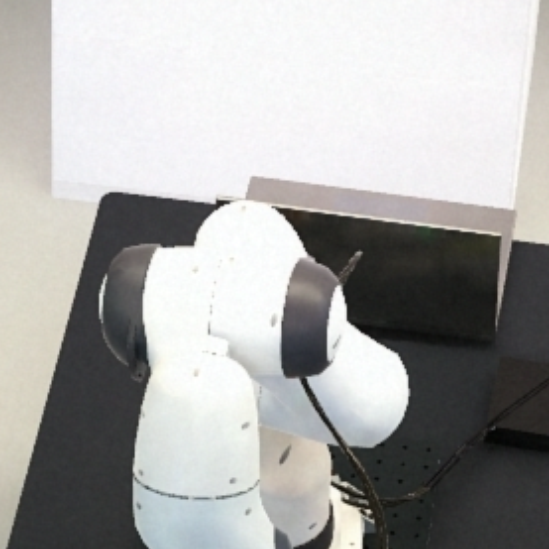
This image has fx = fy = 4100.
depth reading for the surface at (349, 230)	4.4 m
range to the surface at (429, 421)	4.5 m
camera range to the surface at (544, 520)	4.4 m
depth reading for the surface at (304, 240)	4.5 m
